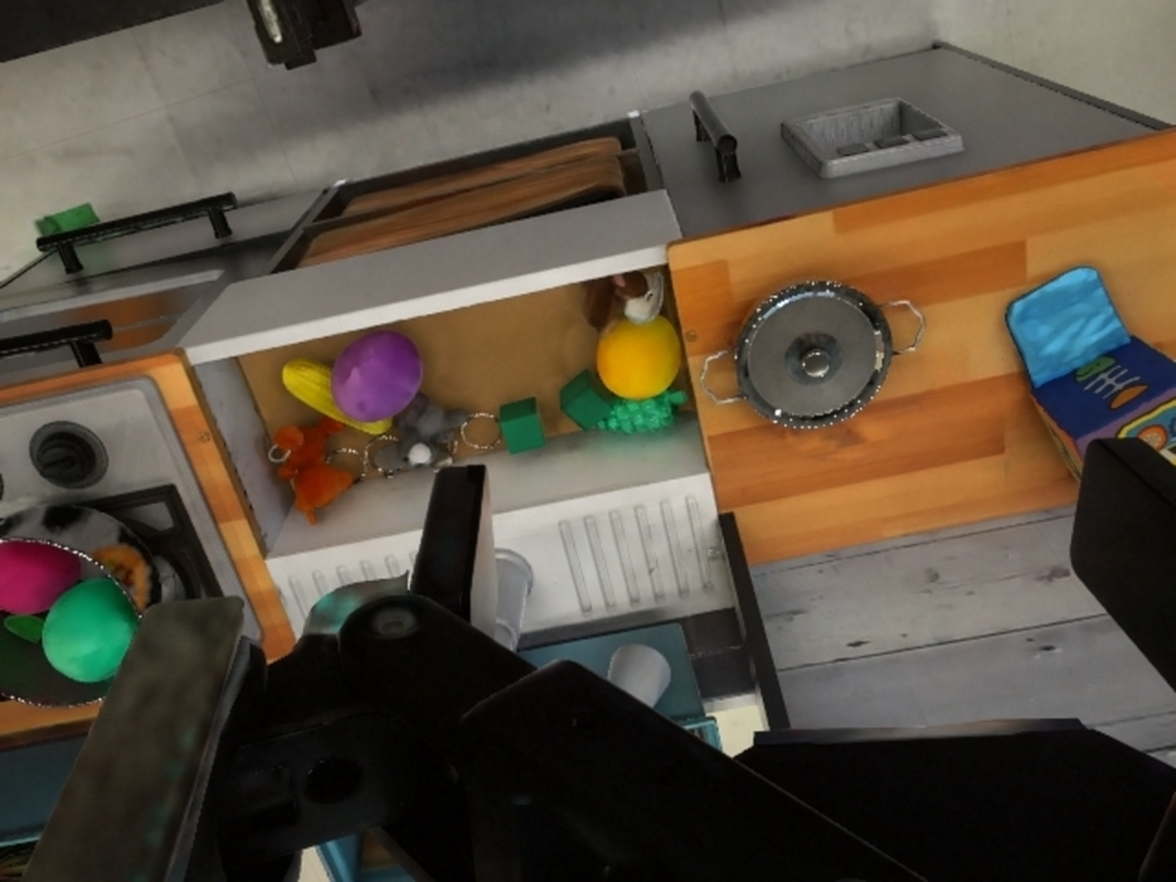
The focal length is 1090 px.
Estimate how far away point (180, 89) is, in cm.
119.2
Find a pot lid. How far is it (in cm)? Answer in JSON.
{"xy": [800, 344], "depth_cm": 68.2}
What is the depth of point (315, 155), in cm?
122.5
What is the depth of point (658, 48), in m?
1.181
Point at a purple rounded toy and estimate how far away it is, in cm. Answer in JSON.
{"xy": [381, 392], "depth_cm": 76.2}
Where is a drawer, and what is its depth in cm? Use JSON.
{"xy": [245, 236], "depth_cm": 106.6}
